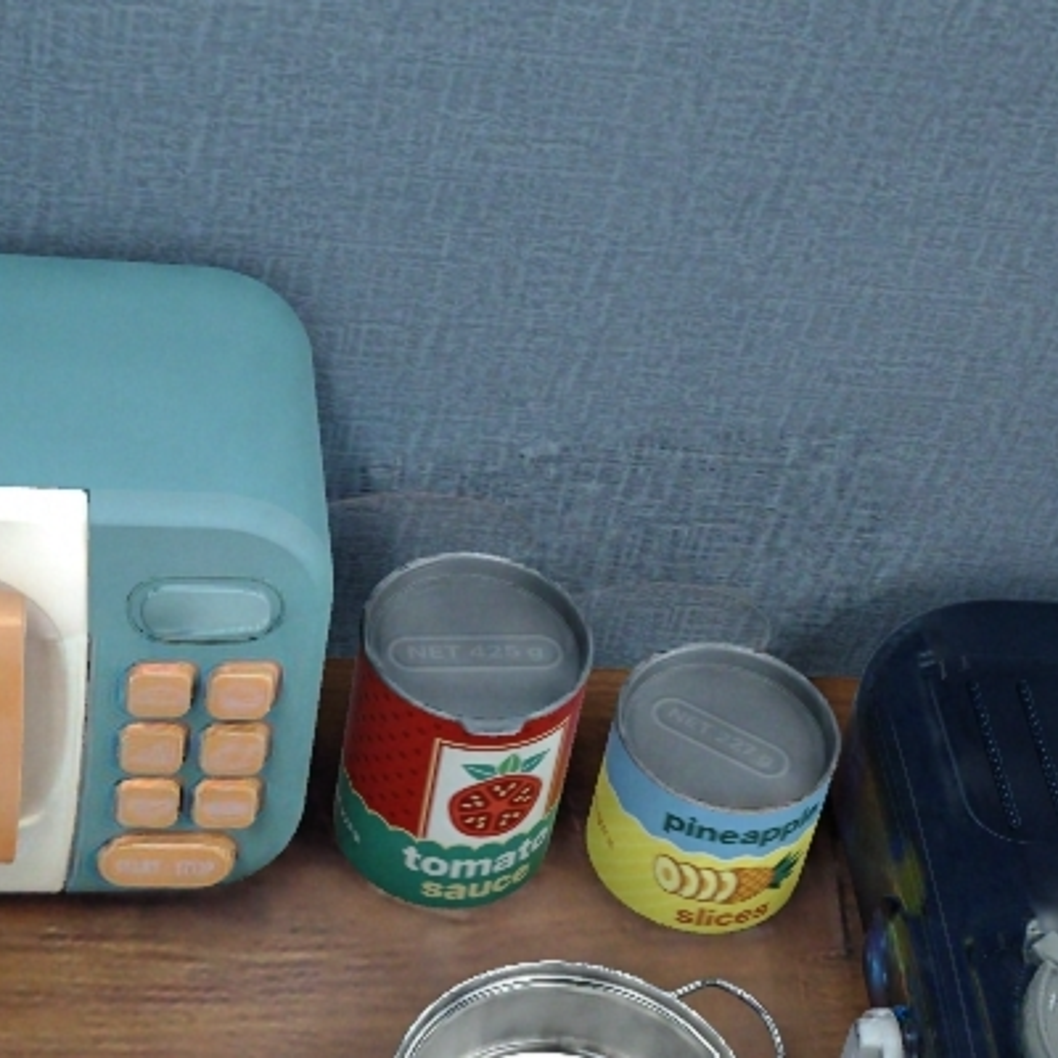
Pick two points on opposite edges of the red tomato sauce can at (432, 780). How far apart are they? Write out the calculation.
True size ≈ 6.4 cm
Edges: (341, 764), (557, 802)
Size in pixels = sqrt((557 - 341)^2 + (802 - 764)^2) = 219 px
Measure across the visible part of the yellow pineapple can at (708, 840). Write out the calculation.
True size ≈ 6.4 cm
Edges: (592, 804), (801, 869)
Size in pixels = sqrt((801 - 592)^2 + (869 - 804)^2) = 219 px
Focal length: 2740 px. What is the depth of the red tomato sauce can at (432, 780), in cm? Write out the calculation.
Distance from the camera = focal length * true size / size in pixels = 2740 * 6.4 / 219 = 80.1 cm
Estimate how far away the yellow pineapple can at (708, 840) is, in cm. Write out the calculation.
Distance from the camera = focal length * true size / size in pixels = 2740 * 6.4 / 219 = 80.1 cm
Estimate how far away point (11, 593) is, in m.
0.70
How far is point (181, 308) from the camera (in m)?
0.75
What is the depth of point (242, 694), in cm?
72.8
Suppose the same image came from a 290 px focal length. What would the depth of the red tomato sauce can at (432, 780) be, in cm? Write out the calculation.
Distance from the camera = focal length * true size / size in pixels = 290 * 6.4 / 219 = 8.5 cm
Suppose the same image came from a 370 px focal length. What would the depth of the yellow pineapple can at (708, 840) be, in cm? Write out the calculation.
Distance from the camera = focal length * true size / size in pixels = 370 * 6.4 / 219 = 10.8 cm
